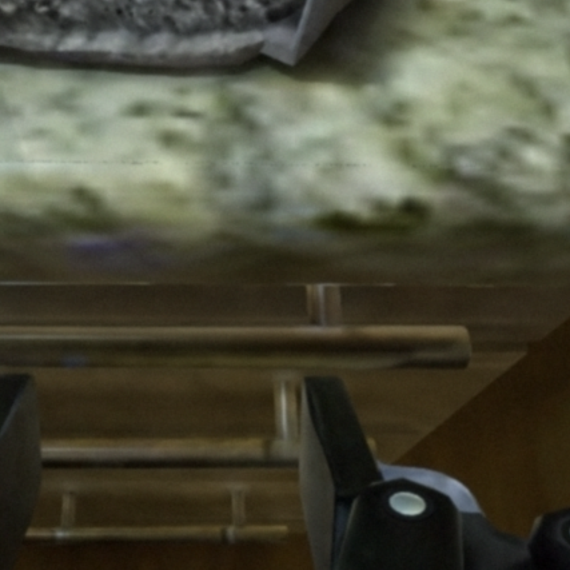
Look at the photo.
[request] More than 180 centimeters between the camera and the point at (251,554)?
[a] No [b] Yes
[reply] a
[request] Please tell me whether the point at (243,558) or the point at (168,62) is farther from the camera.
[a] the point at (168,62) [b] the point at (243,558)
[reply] b
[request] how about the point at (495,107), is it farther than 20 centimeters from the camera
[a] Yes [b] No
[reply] b
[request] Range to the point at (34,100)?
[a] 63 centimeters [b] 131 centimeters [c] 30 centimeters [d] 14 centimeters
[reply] d
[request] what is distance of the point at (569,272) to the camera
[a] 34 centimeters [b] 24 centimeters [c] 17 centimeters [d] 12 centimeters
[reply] c
